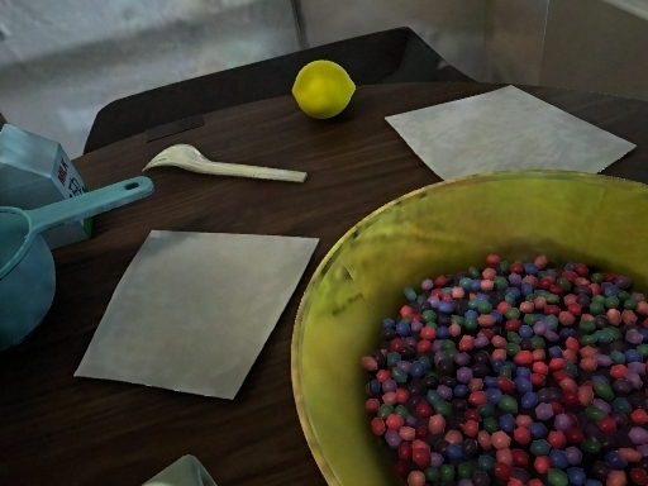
Q: need distance the blue ladle near (x=18, y=274) to the spot at pixel (x=624, y=324)
A: My estimate is 29.0 cm.
Q: Who's closer to the camera, the blue ladle near (x=18, y=274) or the spot at pixel (x=456, y=396)?
A: Looks like the spot at pixel (x=456, y=396).
Q: Which of the spot at pixel (x=236, y=362) and the spot at pixel (x=624, y=324) is at the front, depth-wise?
A: Looks like the spot at pixel (x=624, y=324).
Q: Estimate, in the real 3D scene, the distance from the spot at pixel (x=456, y=396) to the spot at pixel (x=470, y=134).
A: Around 23.5 cm, point to point.
Q: How much distance separates the camera from the spot at pixel (x=470, y=134)?
A: Close to 36.6 cm.
